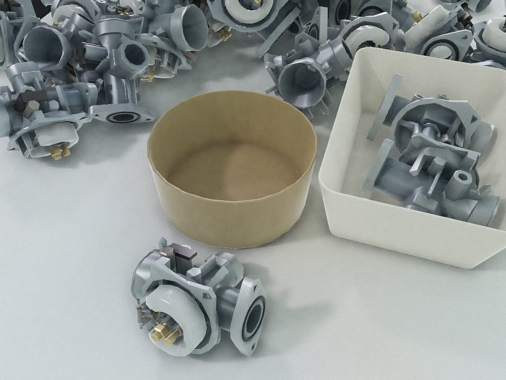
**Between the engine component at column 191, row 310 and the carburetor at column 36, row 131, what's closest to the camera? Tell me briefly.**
The engine component, I think.

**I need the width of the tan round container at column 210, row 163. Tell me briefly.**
Something like 11.0cm.

